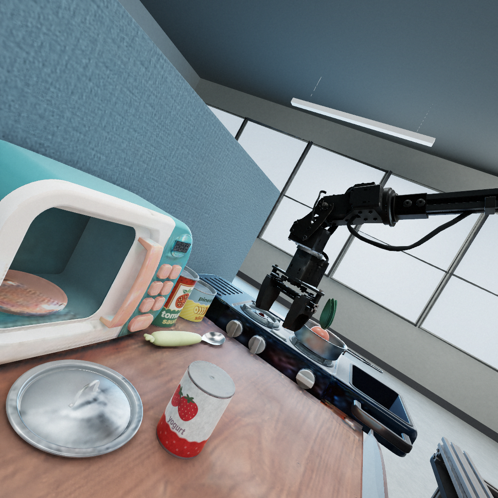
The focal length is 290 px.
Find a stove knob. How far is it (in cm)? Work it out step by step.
Pixel: (306, 376)
Edges: (297, 375), (313, 383)
Span in pixels = √((313 - 297)² + (383 - 375)²) = 18 px
Actual span ≈ 2.7 cm
Depth = focal length × actual span / span in pixels = 290 × 2.7 / 18 = 43.5 cm
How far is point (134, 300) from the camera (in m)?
0.298
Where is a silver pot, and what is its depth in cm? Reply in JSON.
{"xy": [329, 352], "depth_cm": 48.4}
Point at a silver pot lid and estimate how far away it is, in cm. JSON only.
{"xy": [52, 415], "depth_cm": 20.5}
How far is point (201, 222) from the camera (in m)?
0.564
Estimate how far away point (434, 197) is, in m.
0.326
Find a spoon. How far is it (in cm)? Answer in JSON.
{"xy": [181, 339], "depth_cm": 38.2}
